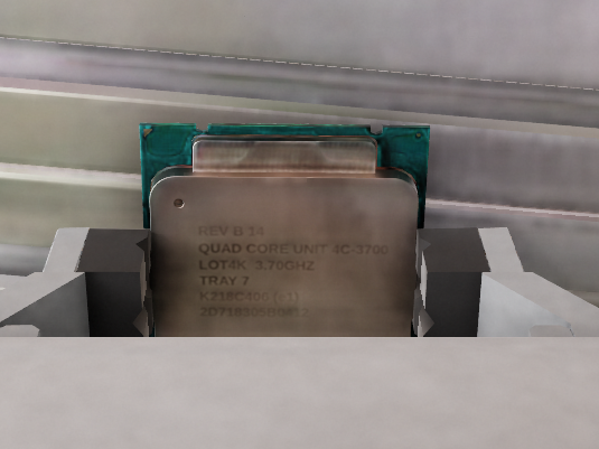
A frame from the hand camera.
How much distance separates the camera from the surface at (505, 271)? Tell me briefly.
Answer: Roughly 18.8 centimetres from the viewpoint.
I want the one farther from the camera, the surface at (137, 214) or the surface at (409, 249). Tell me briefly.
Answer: The surface at (137, 214) is farther.
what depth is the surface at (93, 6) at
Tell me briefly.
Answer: About 22.0 centimetres from the camera.
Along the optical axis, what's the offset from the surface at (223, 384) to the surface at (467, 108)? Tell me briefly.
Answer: by 9.2 centimetres
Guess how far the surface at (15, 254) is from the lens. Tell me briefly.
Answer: Somewhere near 24.9 centimetres.
